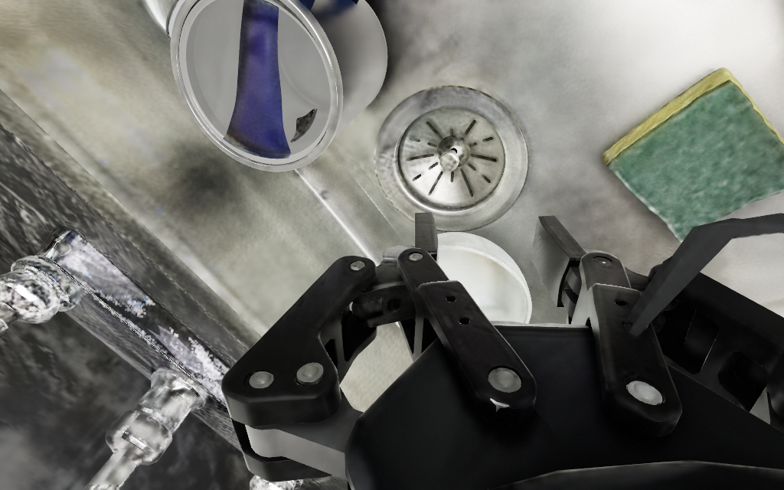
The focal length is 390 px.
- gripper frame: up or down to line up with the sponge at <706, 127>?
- up
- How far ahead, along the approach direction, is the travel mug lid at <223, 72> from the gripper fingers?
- about 2.2 inches
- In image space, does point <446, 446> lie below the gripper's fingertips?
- yes
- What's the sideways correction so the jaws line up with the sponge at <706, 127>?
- right 5.6 inches
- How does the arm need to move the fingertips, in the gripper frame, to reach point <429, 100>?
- left 0.7 inches, up 1.4 inches, forward 5.6 inches
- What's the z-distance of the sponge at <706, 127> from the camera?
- about 9.0 inches
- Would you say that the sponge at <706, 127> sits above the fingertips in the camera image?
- yes
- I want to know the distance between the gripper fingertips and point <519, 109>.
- about 5.4 inches
